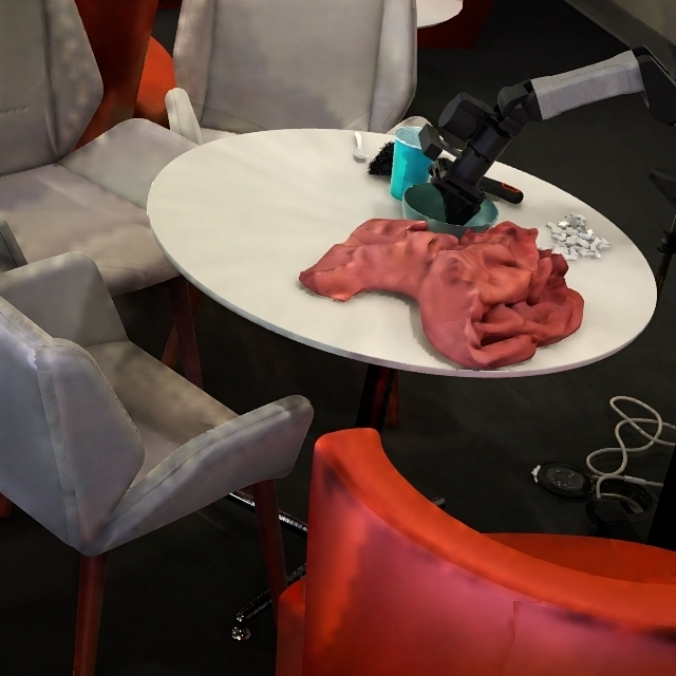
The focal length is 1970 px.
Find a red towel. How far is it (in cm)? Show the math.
Location: (491, 317)
Opposite edges: (311, 290), (581, 296)
Size in pixels = √((581 − 311)² + (296 − 290)²) = 270 px
Real size ≈ 46.4 cm
Depth = focal length × real size / size in pixels = 1970 × 46.4 / 270 = 338.5 cm
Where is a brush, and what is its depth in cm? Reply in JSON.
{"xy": [509, 193], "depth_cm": 368.3}
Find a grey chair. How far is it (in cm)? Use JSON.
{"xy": [141, 461], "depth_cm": 296.7}
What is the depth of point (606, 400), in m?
4.660
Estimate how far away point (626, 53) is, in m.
3.362
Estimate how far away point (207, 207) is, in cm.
344.9
